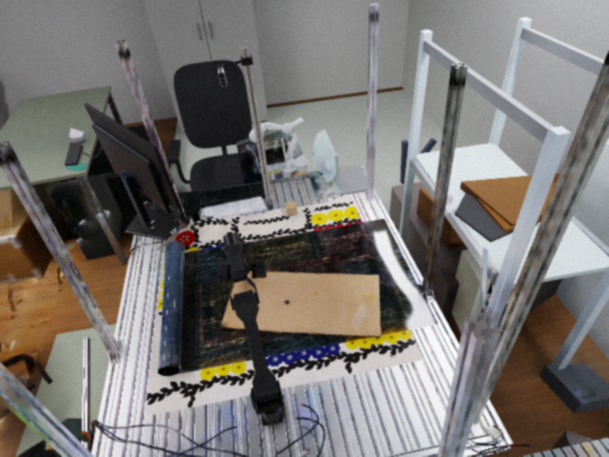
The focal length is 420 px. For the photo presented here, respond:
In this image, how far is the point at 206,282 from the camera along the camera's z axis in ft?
5.633

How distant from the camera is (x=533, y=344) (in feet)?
7.319

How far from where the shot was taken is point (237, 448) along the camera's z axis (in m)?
1.215

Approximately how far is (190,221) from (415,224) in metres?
1.413

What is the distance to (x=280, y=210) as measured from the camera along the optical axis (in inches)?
79.79

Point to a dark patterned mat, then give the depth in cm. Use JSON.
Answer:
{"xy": [362, 256], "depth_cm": 176.5}

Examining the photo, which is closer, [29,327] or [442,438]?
[442,438]

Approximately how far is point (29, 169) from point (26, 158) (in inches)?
6.44

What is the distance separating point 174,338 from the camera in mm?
1446

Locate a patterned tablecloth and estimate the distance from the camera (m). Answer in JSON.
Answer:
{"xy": [287, 363], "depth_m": 1.413}

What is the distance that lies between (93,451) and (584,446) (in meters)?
1.425

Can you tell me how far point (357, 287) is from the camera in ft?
5.361

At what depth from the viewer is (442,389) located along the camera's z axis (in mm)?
1308

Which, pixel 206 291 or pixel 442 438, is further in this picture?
pixel 206 291

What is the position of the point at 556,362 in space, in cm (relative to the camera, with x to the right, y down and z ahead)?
(120.6, 64.1, 200.7)

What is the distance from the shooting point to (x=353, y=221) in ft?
6.391

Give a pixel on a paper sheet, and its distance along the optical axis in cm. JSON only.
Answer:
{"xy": [222, 208], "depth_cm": 207.2}

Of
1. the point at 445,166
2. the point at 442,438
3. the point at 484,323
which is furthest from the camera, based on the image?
the point at 445,166

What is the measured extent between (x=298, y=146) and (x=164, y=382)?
1.412 meters

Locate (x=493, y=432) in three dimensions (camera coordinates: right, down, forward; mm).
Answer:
(531, 574, 1178)

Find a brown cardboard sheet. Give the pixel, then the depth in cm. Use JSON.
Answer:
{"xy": [283, 298], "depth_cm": 161.6}
